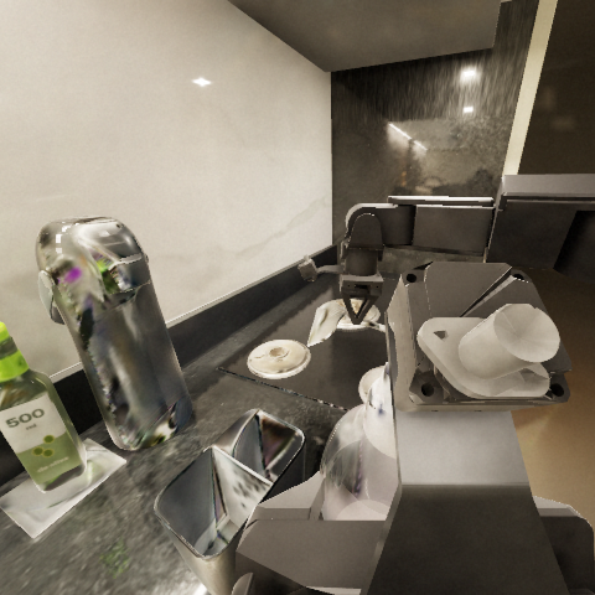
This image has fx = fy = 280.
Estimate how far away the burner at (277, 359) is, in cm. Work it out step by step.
Physical size ≈ 12.9 cm
Endpoints: (248, 359), (309, 359)
Apparent size = 309 − 248 = 61 px
Distance from the camera = focal length × physical size / apparent size = 280 × 12.9 / 61 = 59.2 cm
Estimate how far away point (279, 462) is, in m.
0.329
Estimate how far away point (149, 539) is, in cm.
30.0
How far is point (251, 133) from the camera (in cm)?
67.8
